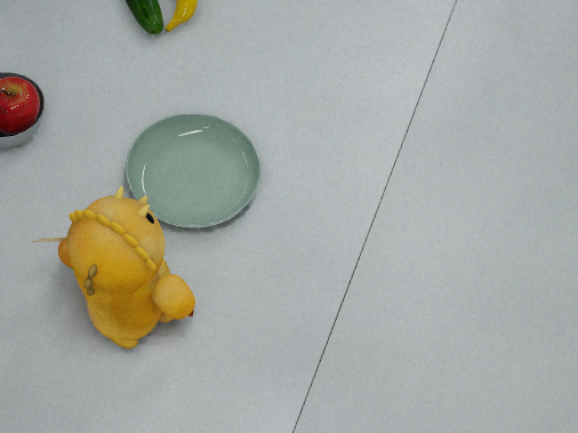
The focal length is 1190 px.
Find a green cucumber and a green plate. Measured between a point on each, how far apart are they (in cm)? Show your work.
Green cucumber: at (141, 5), depth ≈ 190.8 cm
Green plate: at (173, 159), depth ≈ 179.1 cm
Offset across the image ≈ 25.7 cm
Depth offset = 190.8 - 179.1 = 11.7 cm
Straight-line distance = sqrt(offset across the image^2 + depth offset^2) = sqrt(25.7^2 + 11.7^2) = 28.2 cm
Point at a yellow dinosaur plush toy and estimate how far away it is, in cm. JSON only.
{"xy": [119, 291], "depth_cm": 148.6}
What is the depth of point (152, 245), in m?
1.481
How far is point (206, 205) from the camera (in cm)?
175.6
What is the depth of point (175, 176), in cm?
177.5
